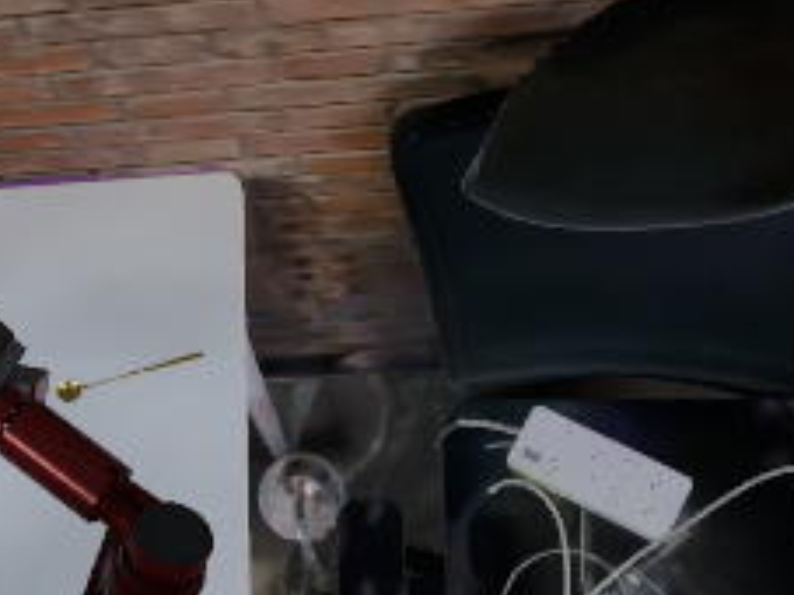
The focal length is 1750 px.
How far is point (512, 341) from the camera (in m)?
2.127
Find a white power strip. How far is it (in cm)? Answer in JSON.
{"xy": [575, 463], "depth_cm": 221.3}
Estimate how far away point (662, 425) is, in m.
2.245
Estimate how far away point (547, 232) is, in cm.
197.3
